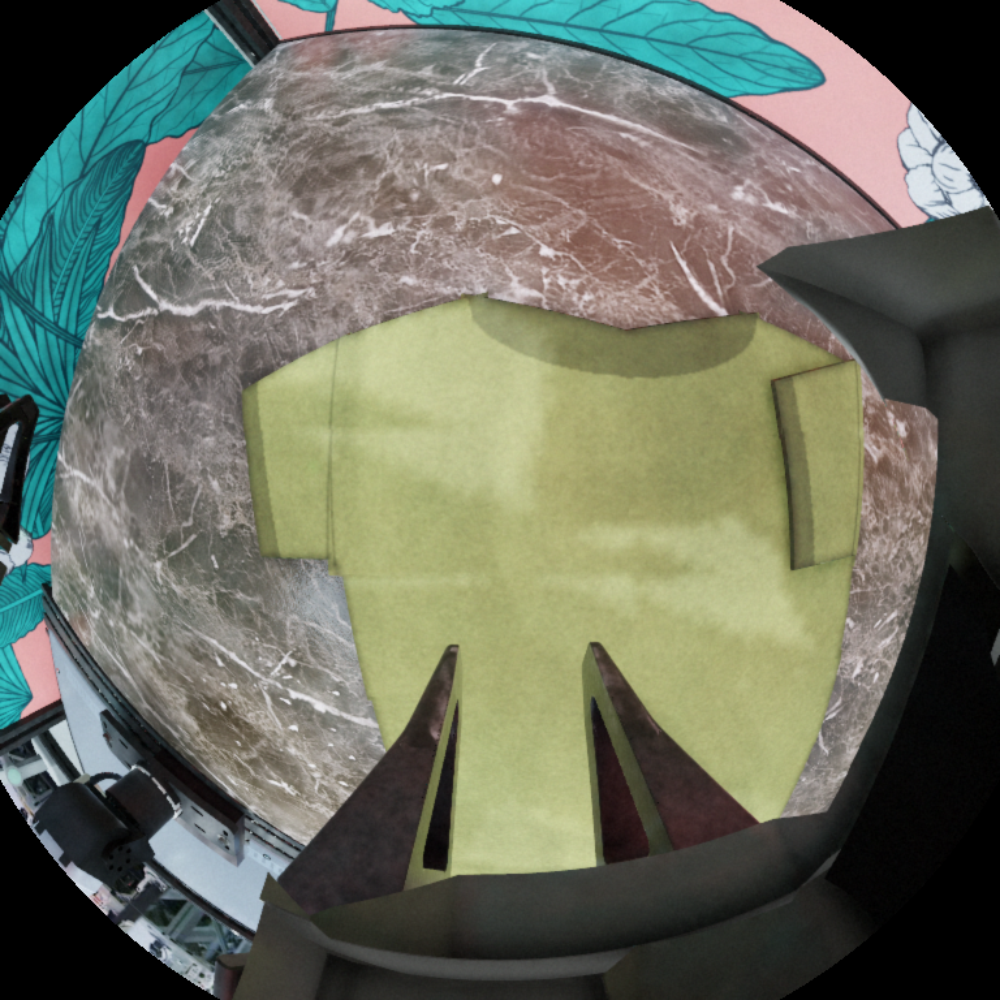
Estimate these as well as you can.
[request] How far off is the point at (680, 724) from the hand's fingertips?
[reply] approximately 15.1 centimeters
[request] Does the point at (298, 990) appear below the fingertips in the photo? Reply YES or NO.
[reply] YES
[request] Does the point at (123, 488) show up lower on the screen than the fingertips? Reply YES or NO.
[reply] NO
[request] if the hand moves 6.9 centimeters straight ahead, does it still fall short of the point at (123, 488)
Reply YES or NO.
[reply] YES
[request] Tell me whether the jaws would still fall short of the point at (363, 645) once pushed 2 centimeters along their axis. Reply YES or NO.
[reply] YES
